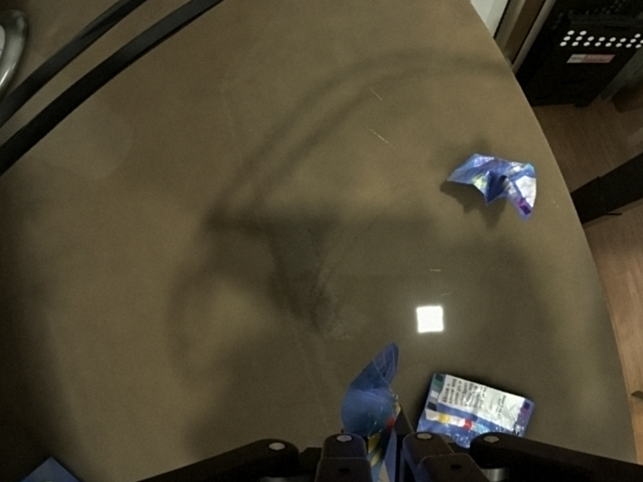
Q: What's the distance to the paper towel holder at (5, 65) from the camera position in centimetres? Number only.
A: 34.4
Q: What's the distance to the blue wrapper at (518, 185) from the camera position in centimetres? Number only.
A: 22.1
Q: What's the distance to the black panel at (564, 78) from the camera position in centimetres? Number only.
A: 97.2
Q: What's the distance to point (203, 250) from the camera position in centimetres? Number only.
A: 28.9
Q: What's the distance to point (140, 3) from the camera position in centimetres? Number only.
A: 7.9
